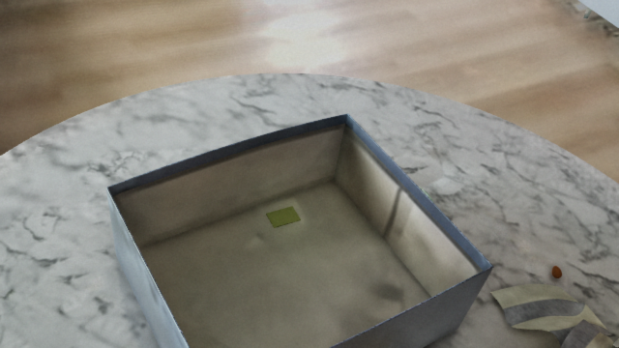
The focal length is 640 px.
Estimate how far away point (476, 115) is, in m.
1.022
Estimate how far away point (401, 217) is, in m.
0.755
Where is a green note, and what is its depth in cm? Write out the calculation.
Pixel: (280, 219)
Endpoints: (269, 220), (296, 213)
Size in pixels = sqrt((296 - 269)^2 + (220 - 213)^2) = 28 px
Real size: about 3.7 cm
Depth = focal length * real size / size in pixels = 640 * 3.7 / 28 = 84.6 cm
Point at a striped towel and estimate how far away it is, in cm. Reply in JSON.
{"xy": [532, 305], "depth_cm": 74.5}
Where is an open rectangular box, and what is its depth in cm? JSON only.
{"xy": [374, 245], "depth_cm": 79.4}
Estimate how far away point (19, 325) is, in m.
0.660
